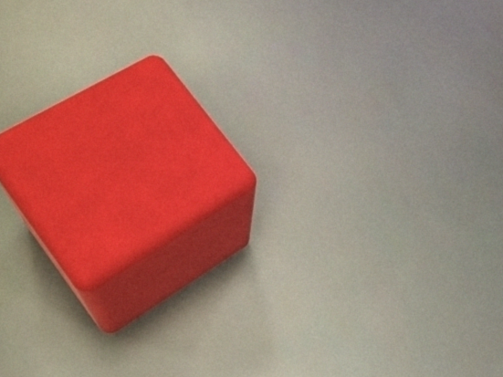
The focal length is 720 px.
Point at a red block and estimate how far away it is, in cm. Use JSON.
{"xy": [149, 210], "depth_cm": 13.3}
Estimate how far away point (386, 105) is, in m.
0.194
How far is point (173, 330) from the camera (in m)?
0.163
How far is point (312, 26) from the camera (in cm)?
19.9
